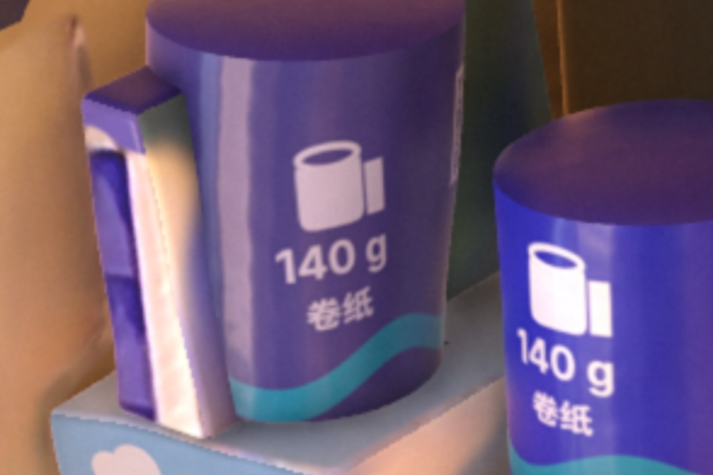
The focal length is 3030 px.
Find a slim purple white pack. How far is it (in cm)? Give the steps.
Location: (158, 163)
Edges: (121, 77), (183, 433)
Size in pixels = √((183 - 121)² + (433 - 77)²) = 361 px
Actual size ≈ 12.0 cm
Depth = focal length × actual size / size in pixels = 3030 × 12.0 / 361 = 100.7 cm
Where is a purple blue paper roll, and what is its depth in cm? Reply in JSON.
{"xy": [323, 272], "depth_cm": 97.6}
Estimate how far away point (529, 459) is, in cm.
99.1
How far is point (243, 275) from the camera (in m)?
0.98
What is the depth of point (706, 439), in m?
0.96
